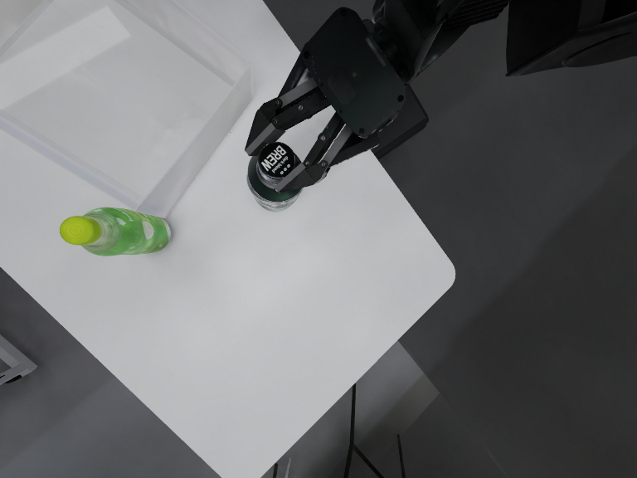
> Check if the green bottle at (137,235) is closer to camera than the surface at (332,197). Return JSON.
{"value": true}
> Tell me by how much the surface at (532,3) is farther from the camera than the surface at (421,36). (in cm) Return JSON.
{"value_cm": 2.7}
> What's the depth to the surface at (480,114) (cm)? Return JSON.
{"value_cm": 148.5}
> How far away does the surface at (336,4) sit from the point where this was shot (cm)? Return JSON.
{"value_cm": 128.5}
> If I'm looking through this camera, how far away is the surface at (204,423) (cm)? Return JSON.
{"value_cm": 40.5}
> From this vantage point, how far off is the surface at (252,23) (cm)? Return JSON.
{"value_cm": 42.3}
